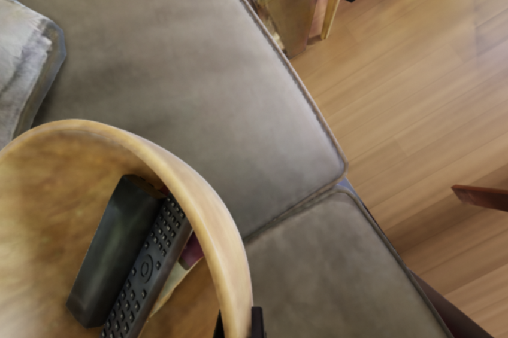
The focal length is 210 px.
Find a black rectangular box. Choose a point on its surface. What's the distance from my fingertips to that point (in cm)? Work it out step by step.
Where the fingertips would meet: pixel (241, 321), depth ≈ 13.1 cm
Black rectangular box: pixel (108, 272), depth ≈ 20.2 cm
Forward = object depth - fingertip depth = 20.2 - 13.1 = 7.1 cm
Right of the fingertips ≈ -13.4 cm
Down from the fingertips ≈ 0.8 cm
Straight-line distance = √(forward² + right² + down²) = √(7.1² + (-13.4)² + 0.8²) = 15.2 cm
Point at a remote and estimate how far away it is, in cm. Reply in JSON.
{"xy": [174, 230], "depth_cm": 19.0}
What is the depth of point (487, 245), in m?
0.632
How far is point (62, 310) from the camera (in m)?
0.229
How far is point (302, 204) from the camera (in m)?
0.287
